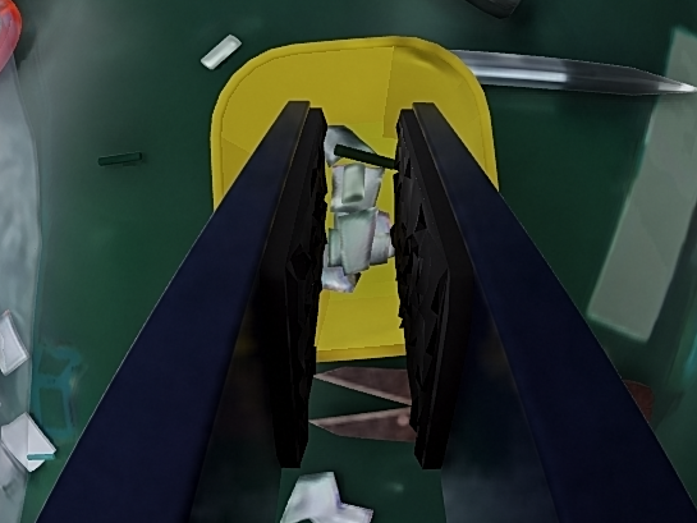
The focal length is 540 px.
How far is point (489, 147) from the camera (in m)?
0.099
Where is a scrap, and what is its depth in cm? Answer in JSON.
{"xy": [358, 257], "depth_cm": 13.9}
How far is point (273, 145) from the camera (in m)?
0.066
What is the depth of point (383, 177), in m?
0.150
